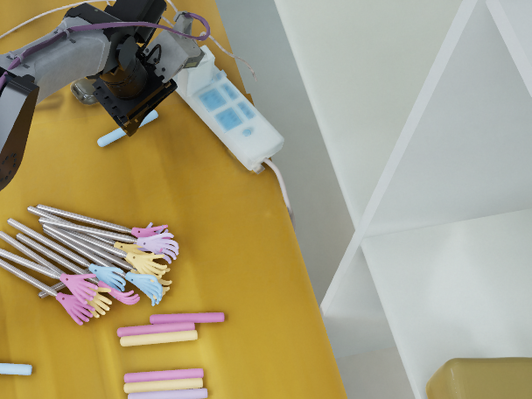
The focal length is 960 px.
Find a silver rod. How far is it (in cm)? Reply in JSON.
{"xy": [108, 276], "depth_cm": 131.5}
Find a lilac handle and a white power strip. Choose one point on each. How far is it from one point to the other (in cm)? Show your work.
Lilac handle: pixel (151, 396), depth ≈ 124.3 cm
White power strip: pixel (236, 110), depth ≈ 145.1 cm
Offset across the image ≈ 40.8 cm
Depth offset = 145.1 − 124.3 = 20.8 cm
Total distance = √(offset across the image² + depth offset²) = √(40.8² + 20.8²) = 45.8 cm
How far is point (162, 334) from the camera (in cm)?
128.6
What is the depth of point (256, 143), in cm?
142.5
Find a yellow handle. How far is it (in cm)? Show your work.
Pixel: (176, 383)
Edges: (124, 388), (202, 382)
Size in pixels = √((202 − 124)² + (388 − 382)²) = 78 px
Actual size ≈ 10.2 cm
Distance from the camera = focal length × actual size ÷ size in pixels = 960 × 10.2 ÷ 78 = 125.5 cm
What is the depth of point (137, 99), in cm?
133.5
